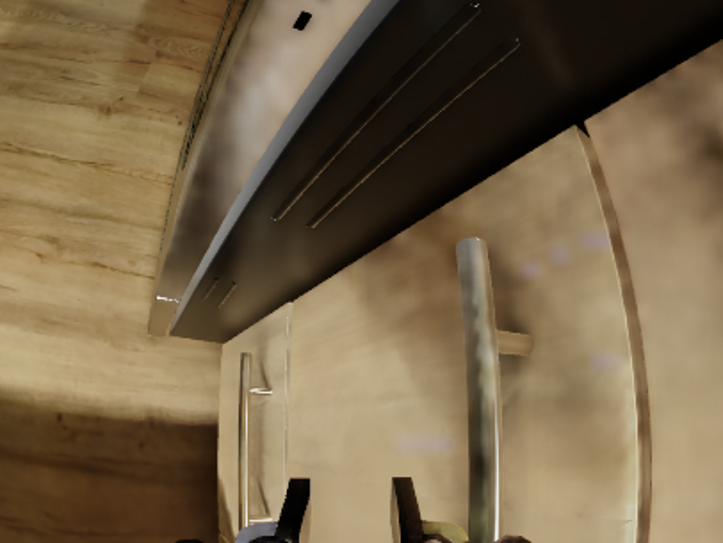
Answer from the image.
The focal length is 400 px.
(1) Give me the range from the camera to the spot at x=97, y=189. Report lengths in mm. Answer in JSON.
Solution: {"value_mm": 655}
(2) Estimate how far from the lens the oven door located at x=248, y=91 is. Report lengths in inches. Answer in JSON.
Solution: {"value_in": 6.0}
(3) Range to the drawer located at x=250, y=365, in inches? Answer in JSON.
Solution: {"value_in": 14.9}
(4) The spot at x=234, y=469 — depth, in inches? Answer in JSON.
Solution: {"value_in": 18.4}
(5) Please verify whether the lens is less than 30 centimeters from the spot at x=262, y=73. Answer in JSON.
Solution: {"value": true}
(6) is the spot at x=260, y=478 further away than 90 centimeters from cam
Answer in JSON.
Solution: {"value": false}
